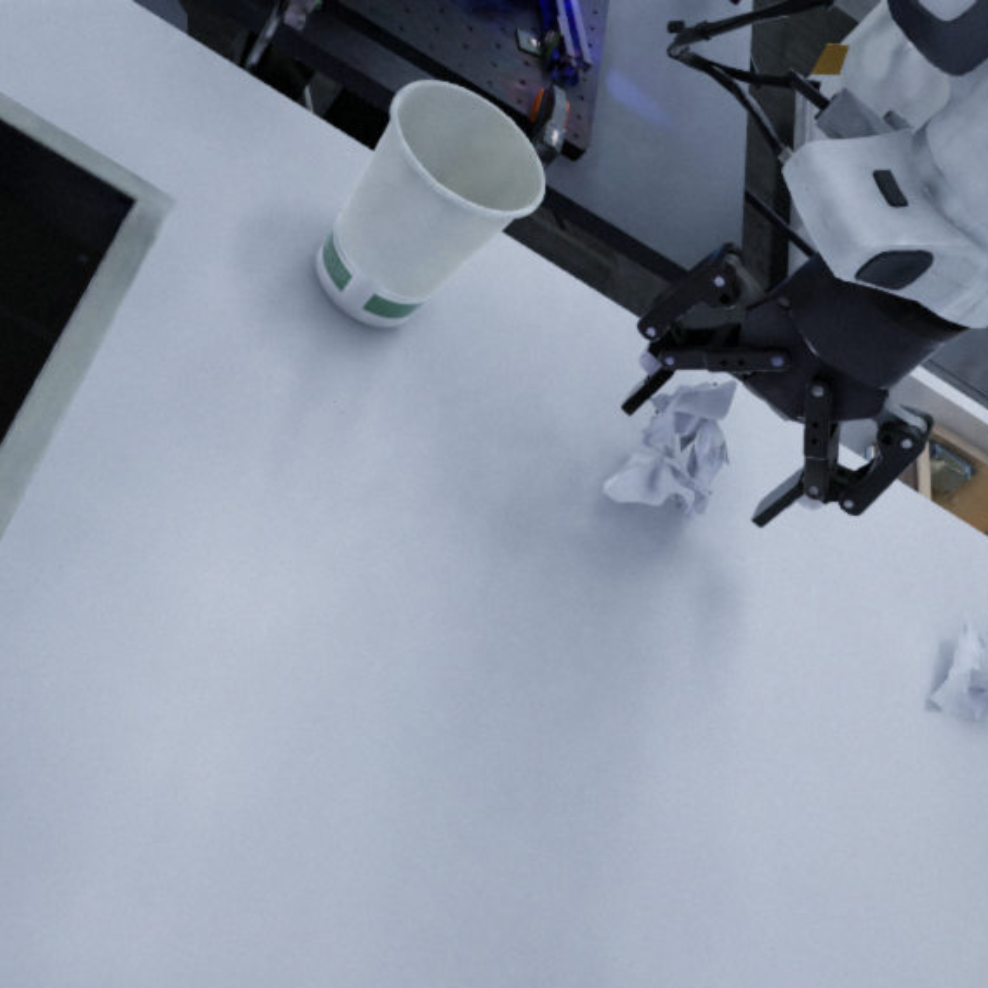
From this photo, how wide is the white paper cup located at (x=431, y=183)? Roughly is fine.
roughly 7 cm

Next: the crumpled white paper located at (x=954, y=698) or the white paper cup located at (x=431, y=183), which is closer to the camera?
the white paper cup

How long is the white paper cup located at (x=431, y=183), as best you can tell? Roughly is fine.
roughly 13 cm

